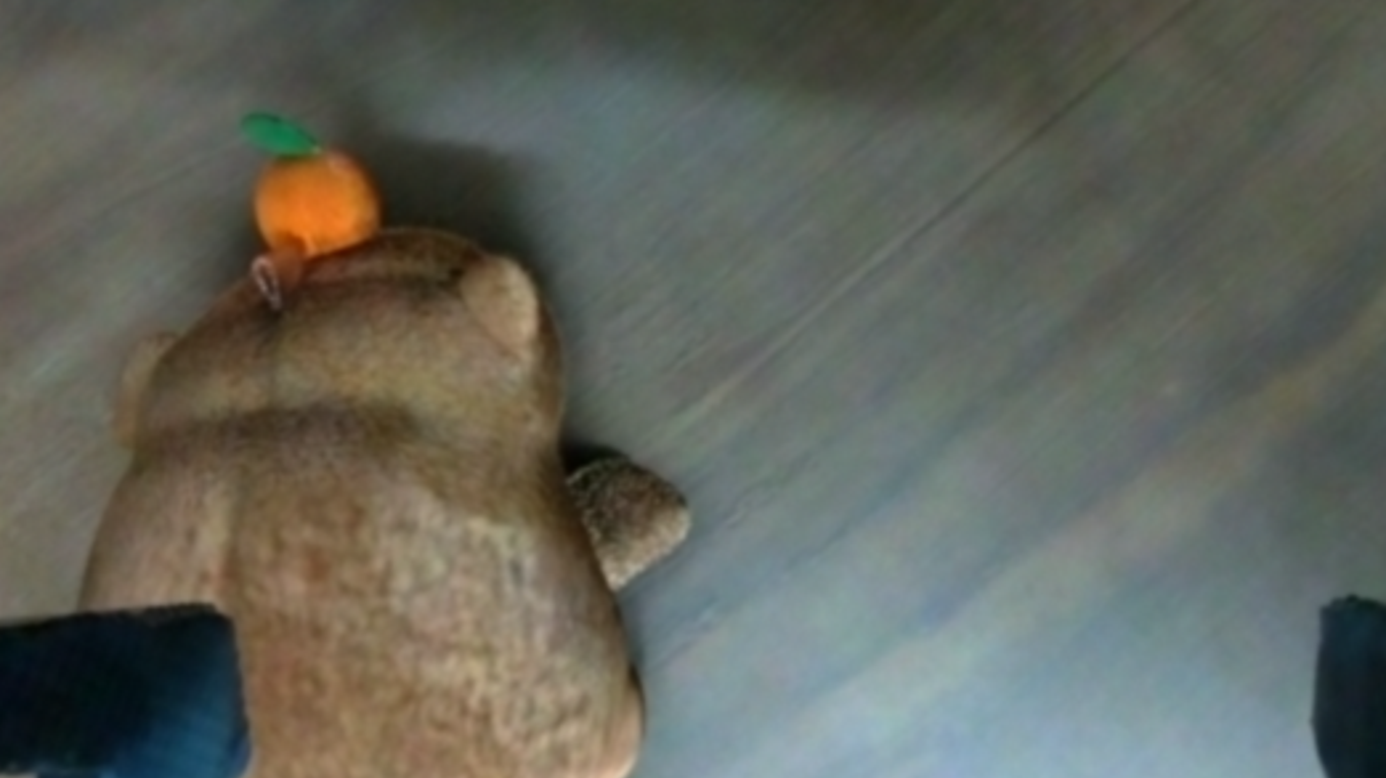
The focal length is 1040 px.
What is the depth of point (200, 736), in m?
0.078
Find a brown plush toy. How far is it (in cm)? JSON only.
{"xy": [370, 588], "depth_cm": 14.0}
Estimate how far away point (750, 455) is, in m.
0.215
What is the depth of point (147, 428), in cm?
15.9
